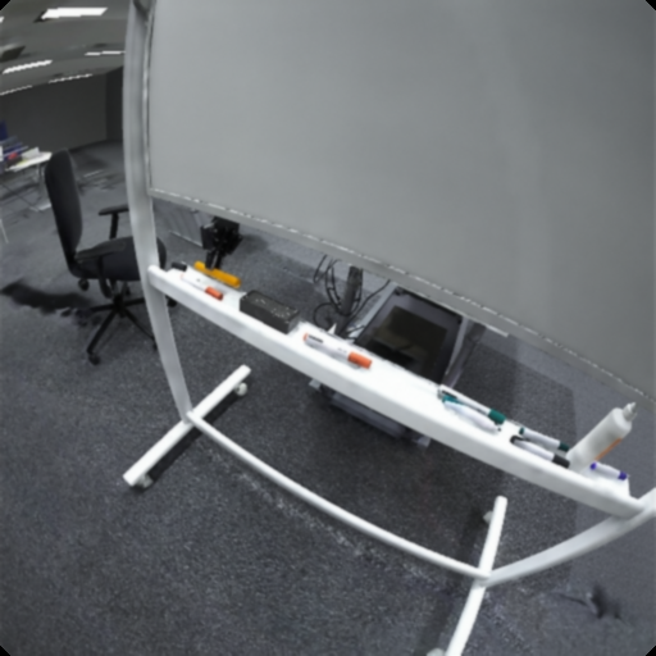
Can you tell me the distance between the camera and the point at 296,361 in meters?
0.56

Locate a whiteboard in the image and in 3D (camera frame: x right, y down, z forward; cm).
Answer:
[497,154], at (17.5, -17.9, 25.7)

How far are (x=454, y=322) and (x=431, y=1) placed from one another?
200.4cm

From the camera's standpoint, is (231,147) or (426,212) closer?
(426,212)

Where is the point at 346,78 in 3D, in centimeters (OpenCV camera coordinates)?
(2.1, -28.7, 28.3)

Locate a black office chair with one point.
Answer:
(117, 256)

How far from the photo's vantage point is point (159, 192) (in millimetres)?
536

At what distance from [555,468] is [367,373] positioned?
0.39 meters

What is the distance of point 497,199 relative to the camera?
0.28m

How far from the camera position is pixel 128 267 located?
1267 mm

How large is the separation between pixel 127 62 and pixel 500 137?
0.66 meters

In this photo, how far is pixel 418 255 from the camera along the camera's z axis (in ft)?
1.20

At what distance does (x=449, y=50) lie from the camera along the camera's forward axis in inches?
8.48

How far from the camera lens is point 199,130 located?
415mm

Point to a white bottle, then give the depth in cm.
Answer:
(586, 449), 39.6 cm

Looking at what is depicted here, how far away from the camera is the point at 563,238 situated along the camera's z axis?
0.26 metres

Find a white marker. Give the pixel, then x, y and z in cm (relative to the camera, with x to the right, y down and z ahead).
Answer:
[326, 347], at (-0.4, 3.6, 57.7)

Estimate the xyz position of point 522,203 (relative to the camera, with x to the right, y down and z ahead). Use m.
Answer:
(0.205, -0.132, 0.270)

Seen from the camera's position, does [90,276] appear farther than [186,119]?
Yes

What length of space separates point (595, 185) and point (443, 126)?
0.567 ft

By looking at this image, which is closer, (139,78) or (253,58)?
(253,58)
